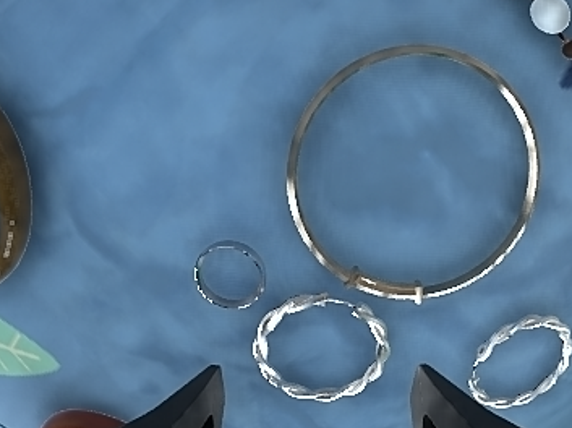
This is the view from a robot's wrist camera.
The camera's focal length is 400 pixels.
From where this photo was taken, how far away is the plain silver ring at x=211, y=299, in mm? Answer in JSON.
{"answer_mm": 112}
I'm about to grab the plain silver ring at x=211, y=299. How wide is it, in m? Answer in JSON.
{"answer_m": 0.020}
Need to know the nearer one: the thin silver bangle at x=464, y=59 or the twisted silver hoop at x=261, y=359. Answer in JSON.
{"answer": "thin silver bangle"}
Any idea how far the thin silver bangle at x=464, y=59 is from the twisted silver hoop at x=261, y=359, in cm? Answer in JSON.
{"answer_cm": 10.2}
